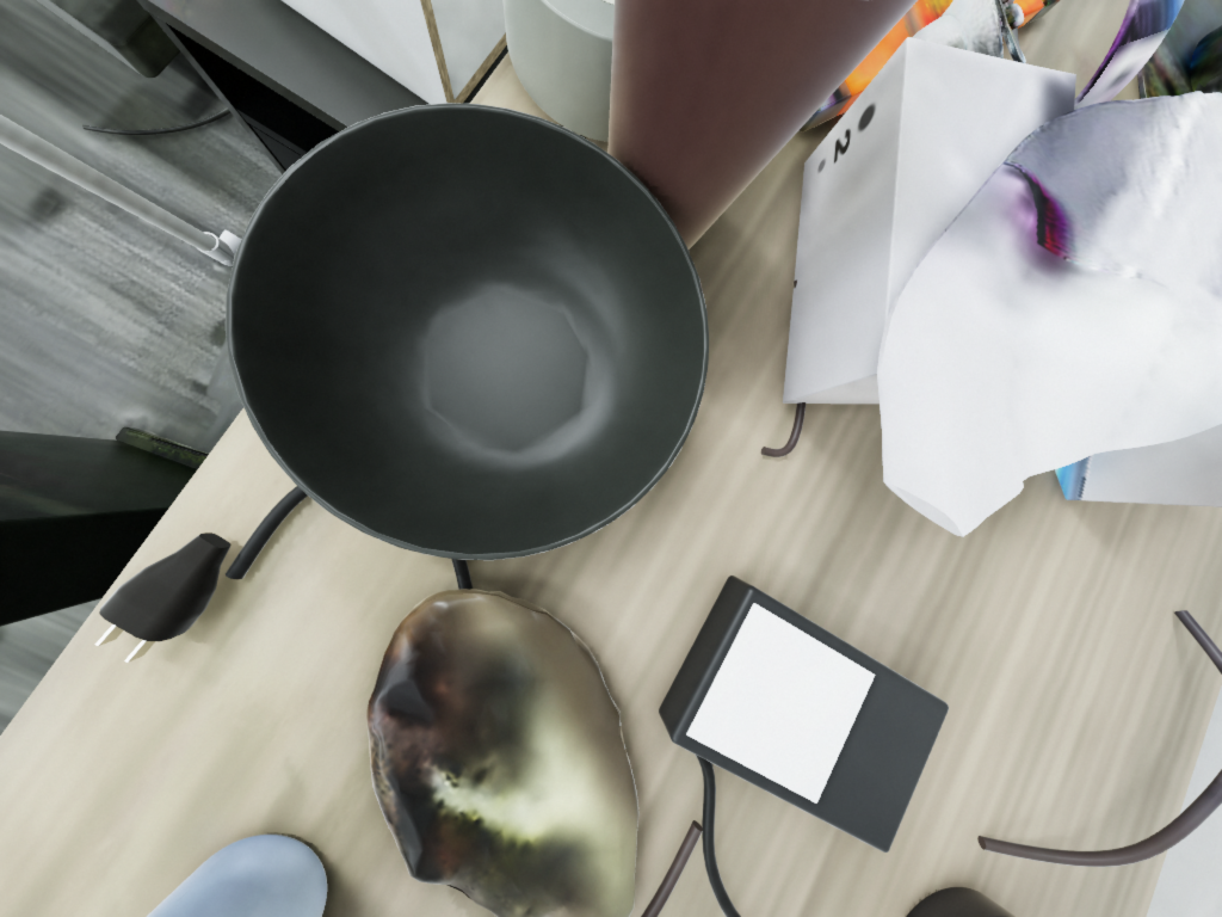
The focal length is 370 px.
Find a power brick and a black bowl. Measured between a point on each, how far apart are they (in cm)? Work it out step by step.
Power brick: pixel (792, 682), depth ≈ 18.7 cm
Black bowl: pixel (491, 398), depth ≈ 19.0 cm
Difference in the image plane ≈ 21.0 cm
Depth difference = 19.0 − 18.7 = 0.3 cm
Straight-line distance = √(difference in the image plane² + depth difference²) = √(21.0² + 0.3²) = 21.0 cm
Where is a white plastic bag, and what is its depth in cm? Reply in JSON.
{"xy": [986, 332], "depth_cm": 14.8}
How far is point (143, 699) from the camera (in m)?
0.163
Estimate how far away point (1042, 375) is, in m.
0.150
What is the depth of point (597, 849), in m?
0.173
